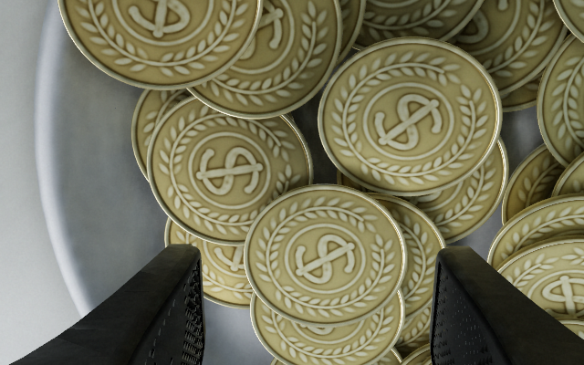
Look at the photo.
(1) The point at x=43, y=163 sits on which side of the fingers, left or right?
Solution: Pretty sure it's left.
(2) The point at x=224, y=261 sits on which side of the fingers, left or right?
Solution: Pretty sure it's left.
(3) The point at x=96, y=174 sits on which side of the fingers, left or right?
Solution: Pretty sure it's left.
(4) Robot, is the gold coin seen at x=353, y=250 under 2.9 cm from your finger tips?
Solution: yep
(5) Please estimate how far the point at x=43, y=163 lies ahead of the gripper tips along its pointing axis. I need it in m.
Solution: 0.010 m.
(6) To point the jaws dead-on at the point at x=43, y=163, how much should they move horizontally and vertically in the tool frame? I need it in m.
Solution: You'd move 0.052 m left and 0.020 m up.
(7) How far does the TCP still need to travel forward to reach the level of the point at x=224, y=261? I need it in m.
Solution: It's 0.024 m.
